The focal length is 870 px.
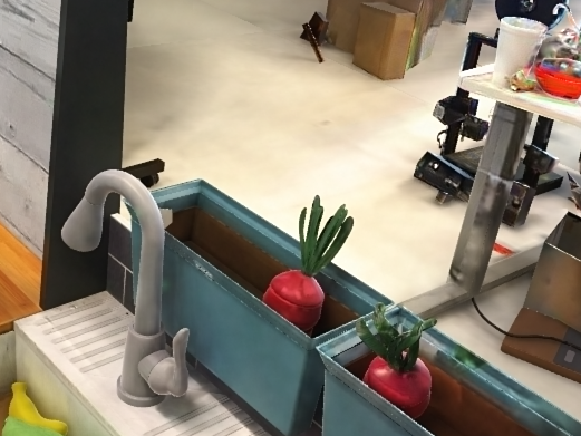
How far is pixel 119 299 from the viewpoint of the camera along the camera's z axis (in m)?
0.955

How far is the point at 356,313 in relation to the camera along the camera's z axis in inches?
29.56

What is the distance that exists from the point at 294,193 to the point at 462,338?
0.747 m

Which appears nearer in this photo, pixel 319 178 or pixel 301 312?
pixel 301 312

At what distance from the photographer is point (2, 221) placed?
1064 millimetres

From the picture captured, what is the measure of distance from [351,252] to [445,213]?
426 millimetres

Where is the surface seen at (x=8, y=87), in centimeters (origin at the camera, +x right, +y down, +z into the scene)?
(-32.7, -15.2, 98.3)

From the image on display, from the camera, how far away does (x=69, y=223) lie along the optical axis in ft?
2.629

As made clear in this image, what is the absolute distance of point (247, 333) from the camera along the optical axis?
73.7 centimetres

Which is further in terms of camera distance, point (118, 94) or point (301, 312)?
point (118, 94)

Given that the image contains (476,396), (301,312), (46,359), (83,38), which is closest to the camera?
(476,396)

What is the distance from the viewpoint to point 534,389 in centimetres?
190.2

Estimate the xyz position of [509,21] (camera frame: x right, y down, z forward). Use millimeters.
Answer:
(433, -391, 1772)

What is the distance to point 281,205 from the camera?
249.0 centimetres

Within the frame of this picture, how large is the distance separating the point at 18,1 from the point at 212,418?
488mm

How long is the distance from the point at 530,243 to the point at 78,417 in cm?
188.9

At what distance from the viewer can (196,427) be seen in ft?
2.631
